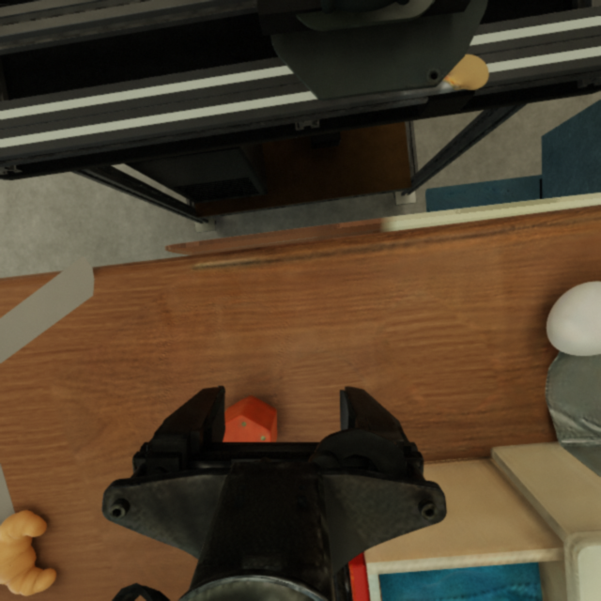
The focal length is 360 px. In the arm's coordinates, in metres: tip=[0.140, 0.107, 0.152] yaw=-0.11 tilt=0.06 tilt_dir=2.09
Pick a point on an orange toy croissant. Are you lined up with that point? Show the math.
Orange toy croissant: at (17, 557)
Where the gripper would land: (295, 356)
Error right in the image ≈ -0.216 m
Error up in the image ≈ -0.157 m
Image right, in the arm's axes = (cos(yaw), sin(yaw)) = (cos(-0.11), sin(-0.11)) = (0.994, -0.110)
Image up, in the arm's axes = (-sin(yaw), cos(yaw)) = (0.110, 0.994)
Move = error right × image right + error up × image up = -0.216 × (0.994, -0.110) + (-0.157) × (0.110, 0.994) = (-0.232, -0.132) m
Goal = tip + move = (0.140, 0.107) + (-0.232, -0.132) = (-0.092, -0.025) m
Distance to move = √((-0.232)² + (-0.132)²) = 0.267 m
Lined up (within 0.02 m)? 0.267 ≥ 0.02, so no
